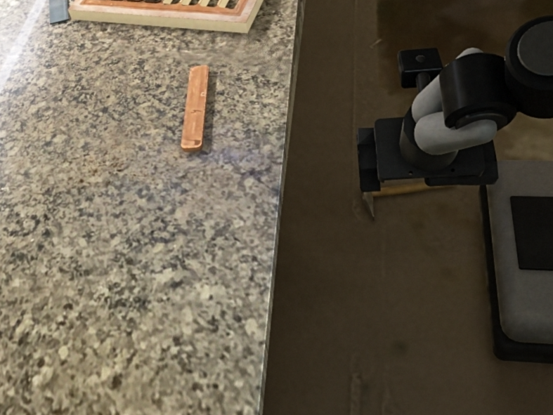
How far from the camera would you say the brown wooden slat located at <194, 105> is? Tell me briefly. Looking through the camera, the brown wooden slat located at <194, 105> is about 68.9cm away.
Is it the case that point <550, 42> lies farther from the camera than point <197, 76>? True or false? False
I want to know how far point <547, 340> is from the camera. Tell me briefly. From where the picture was taken, point <547, 340> is about 136.2cm away.
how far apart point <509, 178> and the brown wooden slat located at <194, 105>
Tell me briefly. The brown wooden slat located at <194, 105> lies at a distance from point <509, 178> of about 108.8cm.
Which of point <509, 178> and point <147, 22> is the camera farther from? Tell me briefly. Of point <509, 178> and point <147, 22>, the camera is farther from point <509, 178>.
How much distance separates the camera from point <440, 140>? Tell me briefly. The distance between the lens and point <440, 140> is 58.4cm.
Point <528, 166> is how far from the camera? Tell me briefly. Point <528, 166> appears at a camera distance of 159.1cm.
